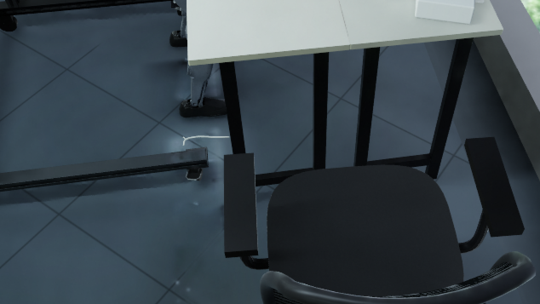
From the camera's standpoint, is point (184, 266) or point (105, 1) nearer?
point (184, 266)

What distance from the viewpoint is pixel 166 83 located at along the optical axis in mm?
2669

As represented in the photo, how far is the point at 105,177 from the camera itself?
2.27 meters

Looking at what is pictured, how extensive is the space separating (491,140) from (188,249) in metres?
1.09

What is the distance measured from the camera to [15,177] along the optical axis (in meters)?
2.25

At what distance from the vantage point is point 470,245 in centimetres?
163.7

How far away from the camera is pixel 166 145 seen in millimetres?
2474

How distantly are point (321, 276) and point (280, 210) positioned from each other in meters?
0.22

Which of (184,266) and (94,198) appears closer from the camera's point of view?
(184,266)

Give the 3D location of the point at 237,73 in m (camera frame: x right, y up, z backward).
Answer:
(-0.131, 0.318, -2.688)

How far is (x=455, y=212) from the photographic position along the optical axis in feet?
7.30

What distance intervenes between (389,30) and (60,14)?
5.850ft

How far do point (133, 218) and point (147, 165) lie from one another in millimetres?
191

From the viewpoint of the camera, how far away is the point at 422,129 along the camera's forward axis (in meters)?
2.46

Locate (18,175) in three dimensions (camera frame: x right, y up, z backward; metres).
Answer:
(-0.830, -0.080, -2.252)

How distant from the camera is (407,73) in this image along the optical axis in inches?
104.18

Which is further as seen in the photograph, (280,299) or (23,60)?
(23,60)
